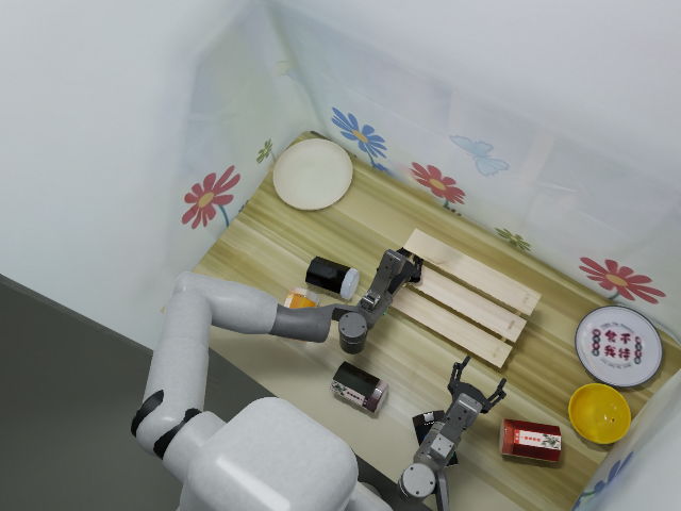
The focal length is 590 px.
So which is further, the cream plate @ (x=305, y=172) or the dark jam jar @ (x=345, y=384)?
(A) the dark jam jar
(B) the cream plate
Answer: (B)
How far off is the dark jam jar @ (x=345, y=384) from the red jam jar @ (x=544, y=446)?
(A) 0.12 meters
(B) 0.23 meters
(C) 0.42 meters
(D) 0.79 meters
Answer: (C)
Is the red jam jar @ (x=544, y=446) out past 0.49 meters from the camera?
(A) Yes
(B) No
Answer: (A)
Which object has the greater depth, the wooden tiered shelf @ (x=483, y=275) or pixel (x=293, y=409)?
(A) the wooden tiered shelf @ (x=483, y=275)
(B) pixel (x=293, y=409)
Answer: (A)
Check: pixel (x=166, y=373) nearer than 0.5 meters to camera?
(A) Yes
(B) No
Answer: (B)
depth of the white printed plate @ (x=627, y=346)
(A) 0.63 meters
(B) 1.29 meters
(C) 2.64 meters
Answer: (B)
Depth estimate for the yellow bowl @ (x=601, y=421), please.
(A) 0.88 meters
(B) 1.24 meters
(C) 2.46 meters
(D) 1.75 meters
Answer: (B)
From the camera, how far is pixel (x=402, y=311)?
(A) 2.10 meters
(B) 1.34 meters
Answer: (B)
